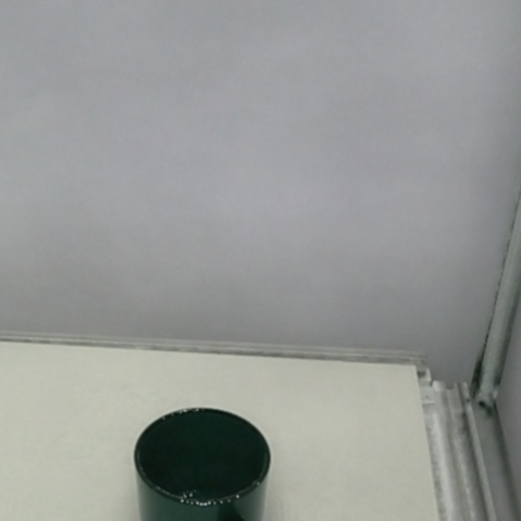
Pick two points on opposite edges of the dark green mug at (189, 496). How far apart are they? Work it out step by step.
Physical span ≈ 8.4 cm
Endpoints: (137, 492), (266, 502)
Apparent span = √((266 - 137)² + (502 - 492)²) = 129 px
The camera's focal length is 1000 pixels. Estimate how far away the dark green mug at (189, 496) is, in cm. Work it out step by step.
Depth = focal length · physical span / apparent span = 1000 · 8.4 / 129 = 65.1 cm
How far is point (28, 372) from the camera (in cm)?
85.7
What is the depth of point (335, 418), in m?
0.81
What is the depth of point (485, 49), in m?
0.75
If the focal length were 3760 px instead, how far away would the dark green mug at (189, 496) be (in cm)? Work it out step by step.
Depth = focal length · physical span / apparent span = 3760 · 8.4 / 129 = 244.8 cm
